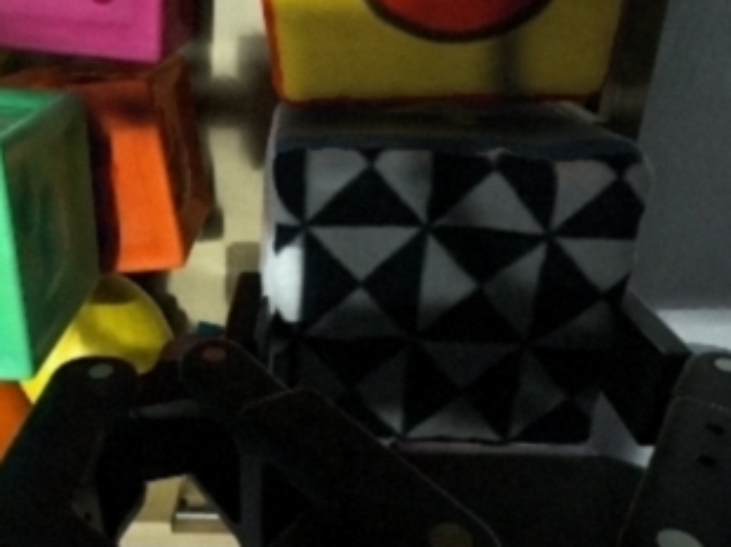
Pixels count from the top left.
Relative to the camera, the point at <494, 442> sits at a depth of 6in.
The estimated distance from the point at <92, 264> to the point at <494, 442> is 5in.
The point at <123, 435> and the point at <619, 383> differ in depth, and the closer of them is the point at <123, 435>.
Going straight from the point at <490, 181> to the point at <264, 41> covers 5in.
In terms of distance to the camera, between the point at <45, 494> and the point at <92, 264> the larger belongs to the point at <92, 264>.
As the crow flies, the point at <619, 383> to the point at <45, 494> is 5in.
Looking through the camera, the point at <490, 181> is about 5in away.
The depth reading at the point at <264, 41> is 9in.
